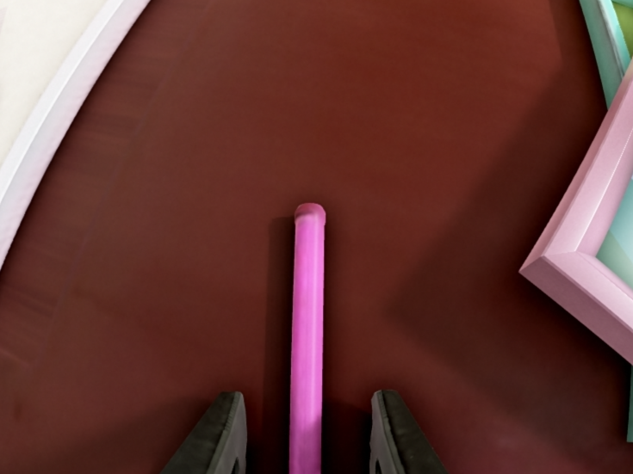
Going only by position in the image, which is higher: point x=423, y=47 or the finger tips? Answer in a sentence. In the image, point x=423, y=47 appears higher than the finger tips.
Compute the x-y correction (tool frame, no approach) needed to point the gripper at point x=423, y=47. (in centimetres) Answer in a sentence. The offset is 3.8 cm to the right and 6.5 cm up.
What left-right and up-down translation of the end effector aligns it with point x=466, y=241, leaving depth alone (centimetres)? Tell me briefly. I'd say 4.2 cm to the right and 2.2 cm up.
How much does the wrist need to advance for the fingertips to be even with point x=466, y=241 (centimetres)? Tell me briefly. 3.6 cm in the pointing direction.
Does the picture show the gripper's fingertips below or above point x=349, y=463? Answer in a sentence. The gripper's fingertips appear above point x=349, y=463 in the picture.
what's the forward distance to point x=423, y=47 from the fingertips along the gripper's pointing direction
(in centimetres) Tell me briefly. Approx. 8.9 cm.
